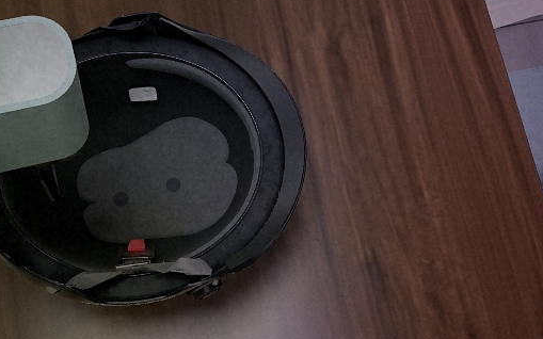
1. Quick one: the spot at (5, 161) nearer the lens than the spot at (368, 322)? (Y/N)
Y
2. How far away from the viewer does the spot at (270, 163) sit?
0.551m
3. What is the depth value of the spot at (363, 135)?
0.679m
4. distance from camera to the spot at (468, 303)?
0.641m
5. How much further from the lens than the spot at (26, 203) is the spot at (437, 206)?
0.096m
